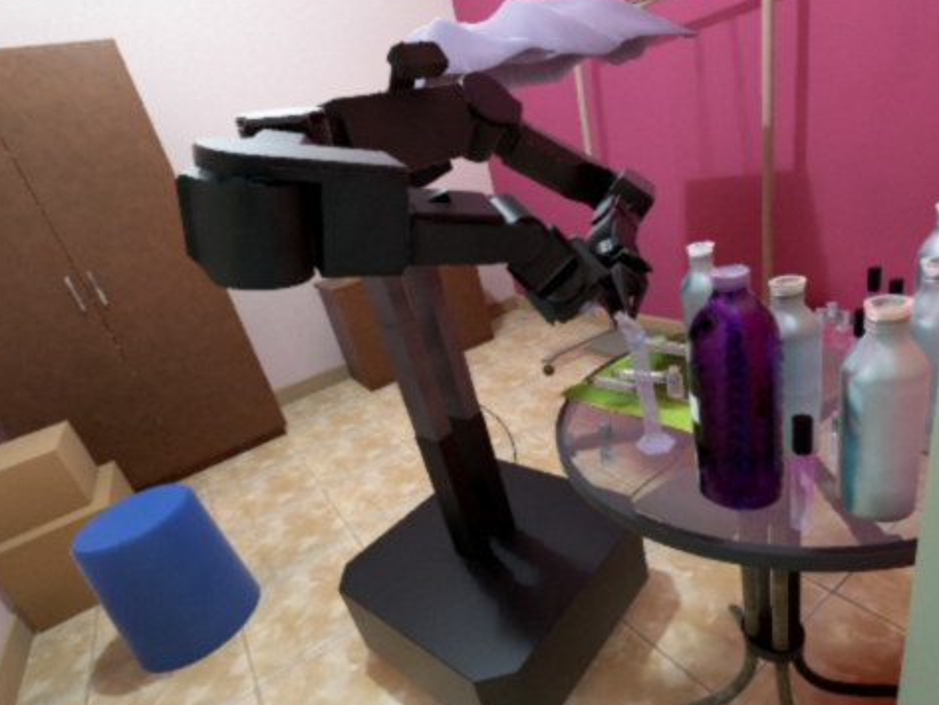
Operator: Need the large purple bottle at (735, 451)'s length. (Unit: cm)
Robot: 25.9 centimetres, roughly.
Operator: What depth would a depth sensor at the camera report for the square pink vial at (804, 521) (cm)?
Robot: It's 51.7 centimetres away.
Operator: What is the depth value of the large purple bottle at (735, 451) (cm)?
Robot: The camera is 53.7 centimetres from the large purple bottle at (735, 451).
